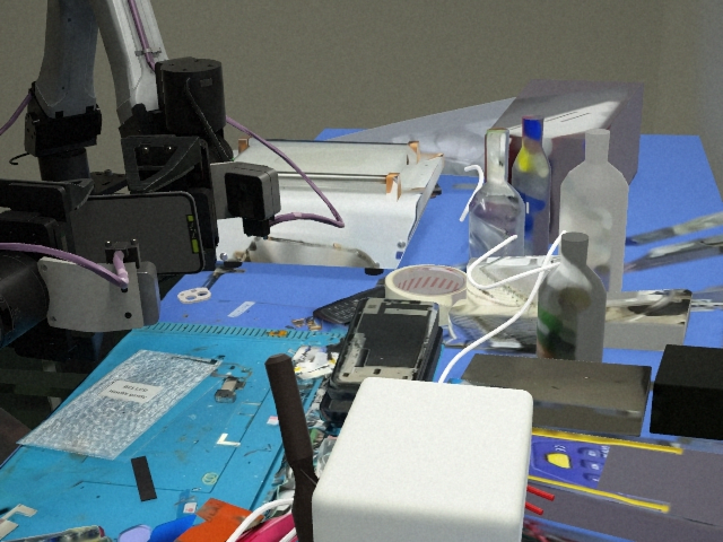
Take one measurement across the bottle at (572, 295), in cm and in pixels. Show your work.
Real size ≈ 6.0 cm
Edge pixels: (537, 293), (606, 298)
Size in pixels = √((606 - 537)² + (298 - 293)²) = 69 px
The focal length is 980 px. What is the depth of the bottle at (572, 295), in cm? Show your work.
Distance = focal length × real size / size in pixels = 980 × 6.0 / 69 = 85.2 cm
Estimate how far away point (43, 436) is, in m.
0.81
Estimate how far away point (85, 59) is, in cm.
115.3
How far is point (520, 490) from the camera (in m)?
0.56
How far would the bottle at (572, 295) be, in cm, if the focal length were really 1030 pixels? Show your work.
Distance = focal length × real size / size in pixels = 1030 × 6.0 / 69 = 89.6 cm
